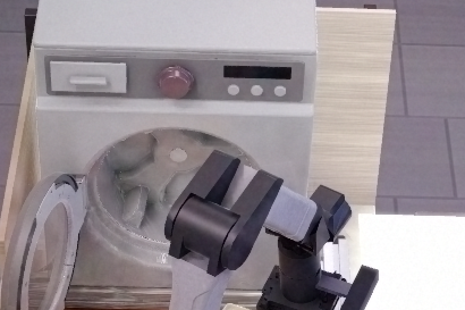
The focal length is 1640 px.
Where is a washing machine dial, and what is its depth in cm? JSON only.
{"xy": [175, 86], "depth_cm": 219.3}
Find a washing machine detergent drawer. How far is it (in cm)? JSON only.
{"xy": [79, 80], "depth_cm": 219.0}
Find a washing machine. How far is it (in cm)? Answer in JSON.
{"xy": [236, 84], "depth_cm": 221.6}
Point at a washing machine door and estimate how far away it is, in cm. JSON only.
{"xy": [45, 211], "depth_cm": 216.3}
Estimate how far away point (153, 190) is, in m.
2.464
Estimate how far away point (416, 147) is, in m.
4.115
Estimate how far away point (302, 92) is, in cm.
222.7
